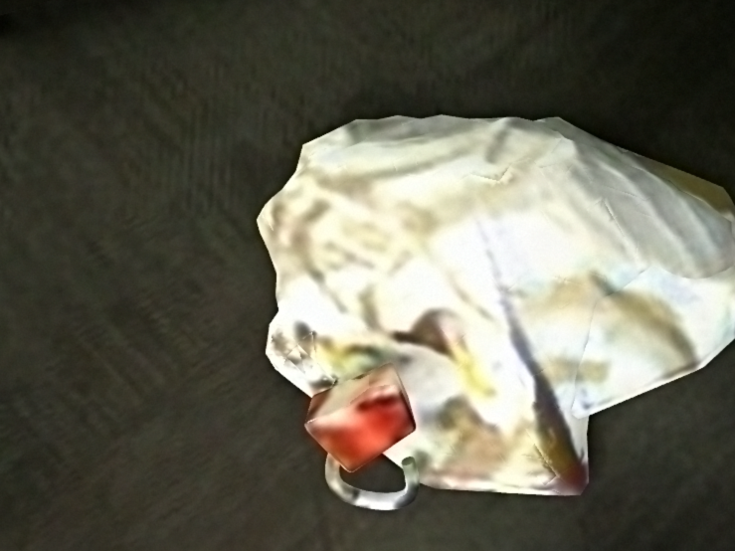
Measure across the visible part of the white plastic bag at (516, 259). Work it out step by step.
Physical size ≈ 33.4 cm
Edge pixels: (505, 117), (535, 494)
Apparent size = √((535 - 505)² + (494 - 117)²) = 378 px
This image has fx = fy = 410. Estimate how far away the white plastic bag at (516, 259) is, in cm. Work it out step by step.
Distance = focal length · physical size / apparent size = 410 · 33.4 / 378 = 36.2 cm
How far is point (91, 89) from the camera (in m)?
0.378
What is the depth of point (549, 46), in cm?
41.7
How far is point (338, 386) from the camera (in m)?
0.329
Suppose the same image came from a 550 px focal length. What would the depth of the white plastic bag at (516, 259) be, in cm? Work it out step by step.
Distance = focal length · physical size / apparent size = 550 · 33.4 / 378 = 48.6 cm
